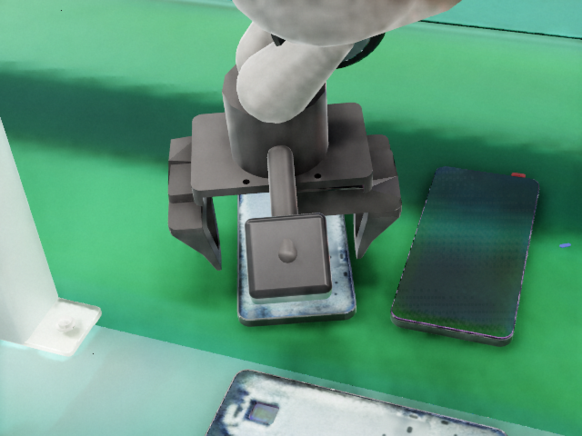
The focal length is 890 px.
Along the camera's viewing axis, the surface at (162, 296) is 598 mm out.
The camera depth at the black phone at (482, 235) is 611 mm.
The range from the camera to the surface at (308, 433) is 498 mm.
From the black phone at (482, 235) to the surface at (406, 411) it is 158 mm.
Relative to the camera, the surface at (175, 276) sits at a depth of 612 mm.
Given the surface at (303, 163) and the surface at (549, 242), the farther one from the lens is the surface at (549, 242).
The estimated depth of the surface at (406, 411) from the camera is 506 mm.
